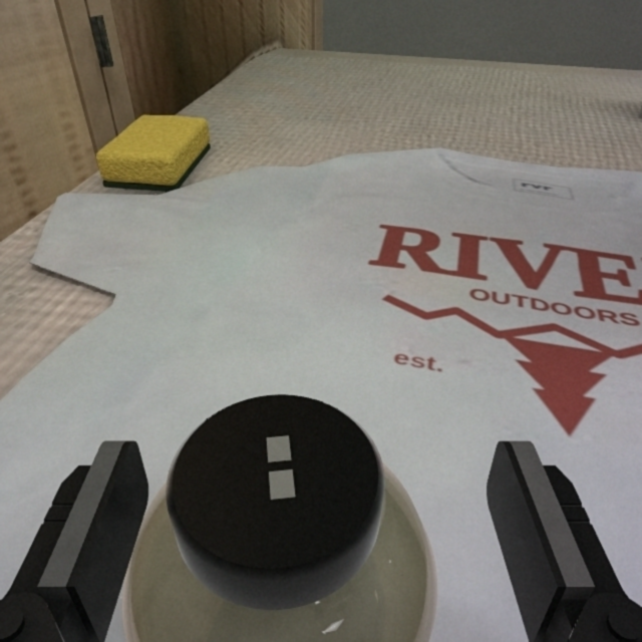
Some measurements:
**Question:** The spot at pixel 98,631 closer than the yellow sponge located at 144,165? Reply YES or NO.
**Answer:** YES

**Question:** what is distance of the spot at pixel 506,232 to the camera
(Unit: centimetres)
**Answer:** about 38.5 centimetres

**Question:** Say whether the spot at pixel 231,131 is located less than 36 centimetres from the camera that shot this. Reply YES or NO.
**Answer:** NO

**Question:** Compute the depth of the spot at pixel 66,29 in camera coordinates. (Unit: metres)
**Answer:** about 0.505 metres

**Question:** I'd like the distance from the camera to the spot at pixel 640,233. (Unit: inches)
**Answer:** about 15.2 inches

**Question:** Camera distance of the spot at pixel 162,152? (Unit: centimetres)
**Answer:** about 43.6 centimetres

